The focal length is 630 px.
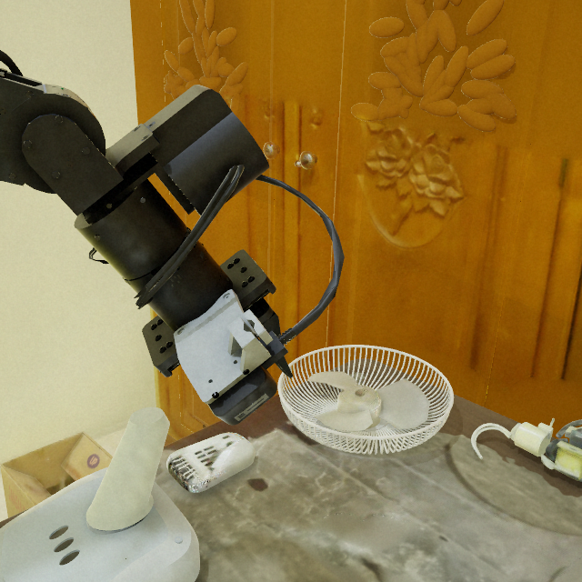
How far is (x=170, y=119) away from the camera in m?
0.392

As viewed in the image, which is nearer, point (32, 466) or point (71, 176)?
point (71, 176)

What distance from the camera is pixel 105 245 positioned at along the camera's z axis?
0.404 meters

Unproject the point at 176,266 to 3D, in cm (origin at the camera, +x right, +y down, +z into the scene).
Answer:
(-7.3, -1.5, 40.0)

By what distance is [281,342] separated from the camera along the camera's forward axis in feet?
1.334

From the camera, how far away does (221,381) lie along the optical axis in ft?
1.294

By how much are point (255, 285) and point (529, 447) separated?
40.7 centimetres

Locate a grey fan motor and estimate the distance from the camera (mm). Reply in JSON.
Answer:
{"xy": [564, 455], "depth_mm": 646}

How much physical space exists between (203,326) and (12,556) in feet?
0.937

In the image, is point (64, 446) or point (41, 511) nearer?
point (41, 511)

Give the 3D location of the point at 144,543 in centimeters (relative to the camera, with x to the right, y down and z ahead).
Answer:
(-12.2, 20.9, 52.0)

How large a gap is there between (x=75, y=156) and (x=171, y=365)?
158mm

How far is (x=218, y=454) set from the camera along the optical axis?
0.667m

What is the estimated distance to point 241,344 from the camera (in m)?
0.374

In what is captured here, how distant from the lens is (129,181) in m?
0.403

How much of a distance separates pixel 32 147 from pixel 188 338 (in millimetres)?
154

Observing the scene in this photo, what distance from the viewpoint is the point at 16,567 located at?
518 mm

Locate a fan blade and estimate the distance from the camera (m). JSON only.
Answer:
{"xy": [394, 404], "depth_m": 0.749}

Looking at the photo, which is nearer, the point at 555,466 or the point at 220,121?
the point at 220,121
